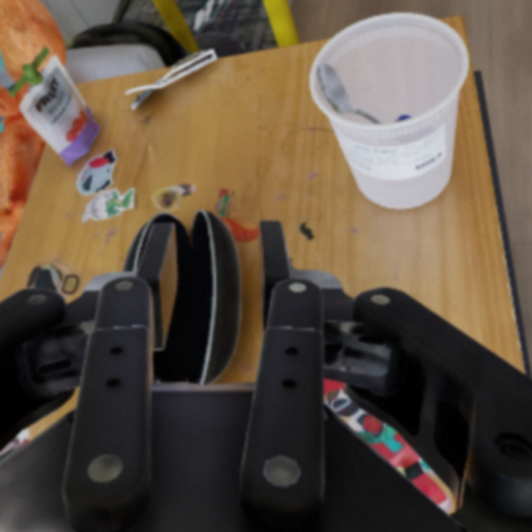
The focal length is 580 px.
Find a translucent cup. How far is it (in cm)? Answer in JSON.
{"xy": [390, 46], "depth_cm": 48.8}
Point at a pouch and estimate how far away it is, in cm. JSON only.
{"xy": [46, 106], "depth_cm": 63.8}
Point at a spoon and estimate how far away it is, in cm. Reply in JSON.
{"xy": [338, 101], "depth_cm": 48.2}
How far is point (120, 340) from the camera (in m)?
0.110
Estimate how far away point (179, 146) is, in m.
0.657
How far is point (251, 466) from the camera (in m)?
0.083
